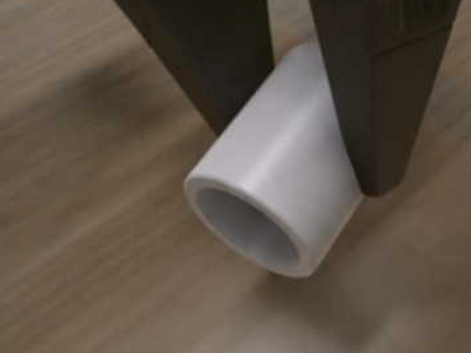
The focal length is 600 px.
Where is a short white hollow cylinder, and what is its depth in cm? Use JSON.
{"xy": [260, 202], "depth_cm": 11.3}
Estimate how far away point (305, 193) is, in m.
0.116
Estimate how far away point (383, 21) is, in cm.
9.5
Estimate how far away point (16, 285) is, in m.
0.167
